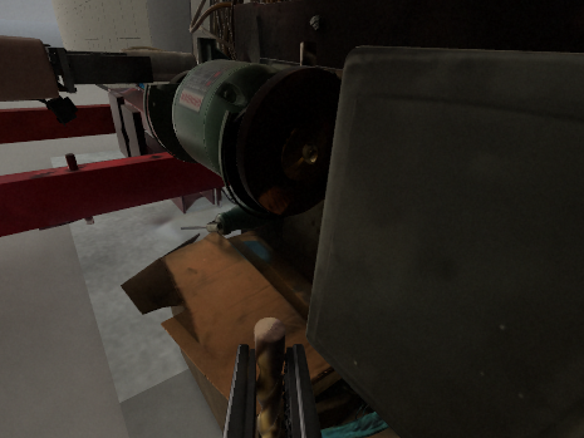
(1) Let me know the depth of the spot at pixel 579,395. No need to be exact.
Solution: 0.10 m
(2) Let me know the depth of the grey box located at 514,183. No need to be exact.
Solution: 0.11 m
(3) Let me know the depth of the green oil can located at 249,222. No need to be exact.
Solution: 0.63 m
